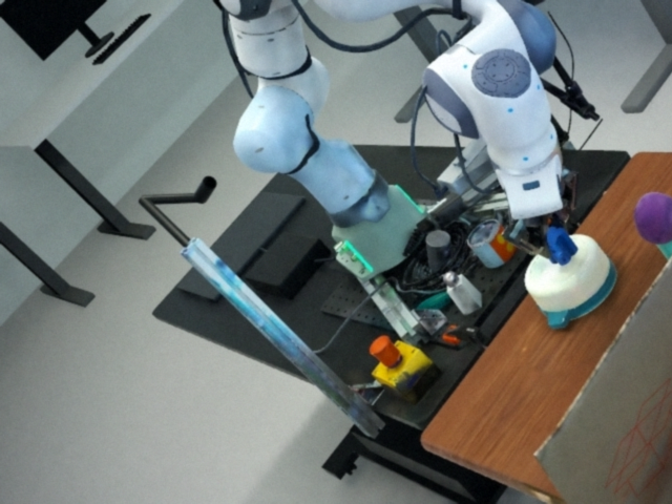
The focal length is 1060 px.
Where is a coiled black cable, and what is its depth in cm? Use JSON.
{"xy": [427, 276], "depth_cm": 183.1}
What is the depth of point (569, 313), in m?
1.509
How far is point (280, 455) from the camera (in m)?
3.176
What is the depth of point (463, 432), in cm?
148.9
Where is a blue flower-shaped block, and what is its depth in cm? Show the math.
Pixel: (564, 254)
Opposite edges: (562, 228), (562, 265)
Size in pixels = 265 - 228 = 37 px
Real size: about 5.3 cm
Distance from the camera = focal length * real size / size in pixels = 1060 * 5.3 / 37 = 151.8 cm
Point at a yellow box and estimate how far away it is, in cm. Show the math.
Pixel: (401, 370)
Opposite edges: (370, 346), (428, 389)
Size in pixels = sqrt((428 - 370)^2 + (389 - 346)^2) = 72 px
Real size: about 11.5 cm
Distance from the camera = focal length * real size / size in pixels = 1060 * 11.5 / 72 = 169.3 cm
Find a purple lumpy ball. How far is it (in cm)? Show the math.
Pixel: (662, 228)
Opposite edges: (649, 193), (666, 243)
Size in pixels = sqrt((666 - 649)^2 + (243 - 193)^2) = 53 px
Real size: about 6.9 cm
Distance from the camera = focal length * real size / size in pixels = 1060 * 6.9 / 53 = 138.0 cm
